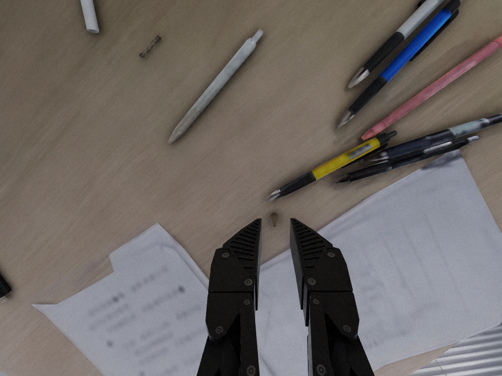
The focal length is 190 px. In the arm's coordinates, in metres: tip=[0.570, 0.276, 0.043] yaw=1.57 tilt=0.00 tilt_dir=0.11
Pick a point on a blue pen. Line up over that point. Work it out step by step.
Blue pen: pixel (441, 16)
Where the gripper would land: (274, 210)
Offset right in the image ≈ 0.138 m
Offset up in the image ≈ 0.185 m
Image right, in the arm's axes = (cos(yaw), sin(yaw)) = (cos(1.57), sin(1.57)) = (0.001, 1.000)
Image up, in the arm's axes = (-sin(yaw), cos(yaw)) = (-1.000, 0.001)
Move = offset right * image right + offset up * image up = 0.138 * (0.001, 1.000) + 0.185 * (-1.000, 0.001) = (-0.185, 0.138) m
New position = tip + move = (0.570, 0.276) + (-0.185, 0.138) = (0.385, 0.414) m
Distance to move = sqrt((-0.185)^2 + 0.138^2) = 0.231 m
Lined up to begin with (within 0.02 m)? 0.231 >= 0.02, so no
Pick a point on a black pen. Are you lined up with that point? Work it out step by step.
Black pen: pixel (425, 153)
Where the gripper would land: (274, 210)
Offset right in the image ≈ 0.147 m
Offset up in the image ≈ 0.067 m
Image right, in the arm's axes = (cos(yaw), sin(yaw)) = (cos(1.57), sin(1.57)) = (0.001, 1.000)
Image up, in the arm's axes = (-sin(yaw), cos(yaw)) = (-1.000, 0.001)
Move = offset right * image right + offset up * image up = 0.147 * (0.001, 1.000) + 0.067 * (-1.000, 0.001) = (-0.067, 0.147) m
New position = tip + move = (0.570, 0.276) + (-0.067, 0.147) = (0.503, 0.423) m
Distance to move = sqrt((-0.067)^2 + 0.147^2) = 0.162 m
Lined up (within 0.02 m)? 0.162 >= 0.02, so no
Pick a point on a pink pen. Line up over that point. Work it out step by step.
Pink pen: pixel (475, 60)
Where the gripper would land: (274, 210)
Offset right in the image ≈ 0.177 m
Offset up in the image ≈ 0.151 m
Image right, in the arm's axes = (cos(yaw), sin(yaw)) = (cos(1.57), sin(1.57)) = (0.001, 1.000)
Image up, in the arm's axes = (-sin(yaw), cos(yaw)) = (-1.000, 0.001)
Move = offset right * image right + offset up * image up = 0.177 * (0.001, 1.000) + 0.151 * (-1.000, 0.001) = (-0.151, 0.177) m
New position = tip + move = (0.570, 0.276) + (-0.151, 0.177) = (0.419, 0.453) m
Distance to move = sqrt((-0.151)^2 + 0.177^2) = 0.233 m
Lined up to begin with (within 0.02 m)? 0.233 >= 0.02, so no
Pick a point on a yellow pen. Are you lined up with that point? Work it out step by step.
Yellow pen: pixel (321, 172)
Where the gripper would land: (274, 210)
Offset right in the image ≈ 0.046 m
Offset up in the image ≈ 0.048 m
Image right, in the arm's axes = (cos(yaw), sin(yaw)) = (cos(1.57), sin(1.57)) = (0.001, 1.000)
Image up, in the arm's axes = (-sin(yaw), cos(yaw)) = (-1.000, 0.001)
Move = offset right * image right + offset up * image up = 0.046 * (0.001, 1.000) + 0.048 * (-1.000, 0.001) = (-0.048, 0.046) m
New position = tip + move = (0.570, 0.276) + (-0.048, 0.046) = (0.522, 0.322) m
Distance to move = sqrt((-0.048)^2 + 0.046^2) = 0.066 m
Lined up (within 0.02 m)? 0.066 >= 0.02, so no
